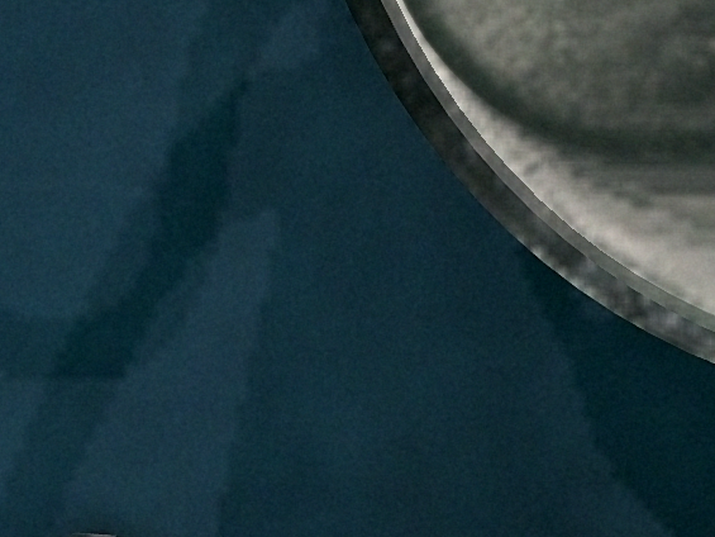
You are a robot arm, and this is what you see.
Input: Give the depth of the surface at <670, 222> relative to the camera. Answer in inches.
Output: About 4 in
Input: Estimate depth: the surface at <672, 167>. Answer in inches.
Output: About 5 in
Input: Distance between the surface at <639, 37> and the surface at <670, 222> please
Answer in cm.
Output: About 5 cm
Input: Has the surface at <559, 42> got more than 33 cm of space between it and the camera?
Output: No
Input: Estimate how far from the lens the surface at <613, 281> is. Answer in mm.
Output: About 62 mm
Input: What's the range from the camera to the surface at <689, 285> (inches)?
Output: About 3 in
